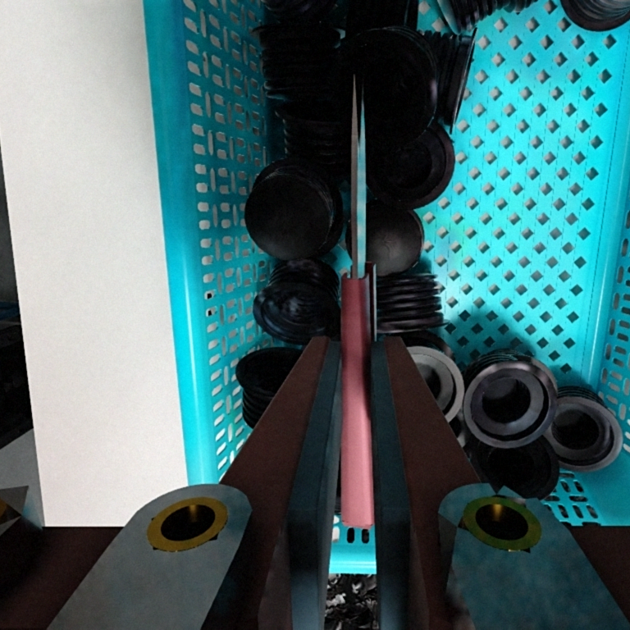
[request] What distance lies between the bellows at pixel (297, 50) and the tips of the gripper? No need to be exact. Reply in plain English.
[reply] From the end effector fingertips to the bellows at pixel (297, 50) it is 13 centimeters.
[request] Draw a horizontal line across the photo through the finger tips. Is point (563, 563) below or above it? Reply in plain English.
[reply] Point (563, 563) appears below the finger tips in the photo.
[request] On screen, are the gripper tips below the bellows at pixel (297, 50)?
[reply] Yes.
